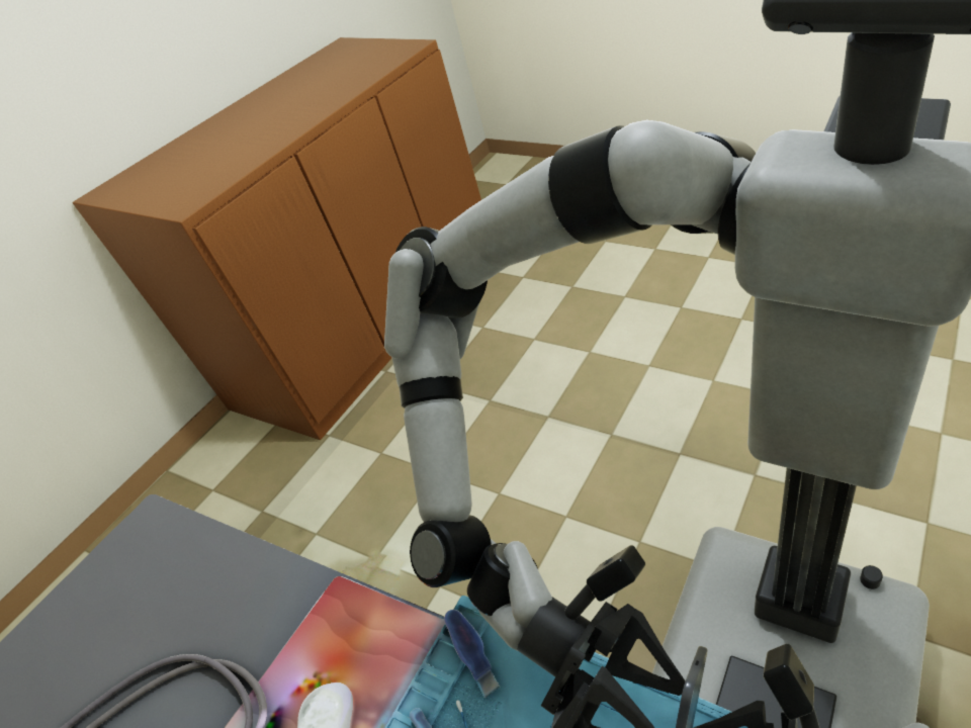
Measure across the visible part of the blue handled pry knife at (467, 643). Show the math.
True size ≈ 11.4 cm
Opposite edges: (451, 609), (492, 692)
Size in the image = sqrt((492 - 451)^2 + (692 - 609)^2) = 93 px
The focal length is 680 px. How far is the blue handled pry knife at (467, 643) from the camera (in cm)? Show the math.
Depth = focal length * true size / size in the image = 680 * 11.4 / 93 = 83.4 cm
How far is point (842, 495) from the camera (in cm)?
100.4
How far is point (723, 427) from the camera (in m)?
1.979
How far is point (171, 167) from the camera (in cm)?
183.2
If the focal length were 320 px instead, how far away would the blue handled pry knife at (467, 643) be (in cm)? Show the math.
Depth = focal length * true size / size in the image = 320 * 11.4 / 93 = 39.2 cm
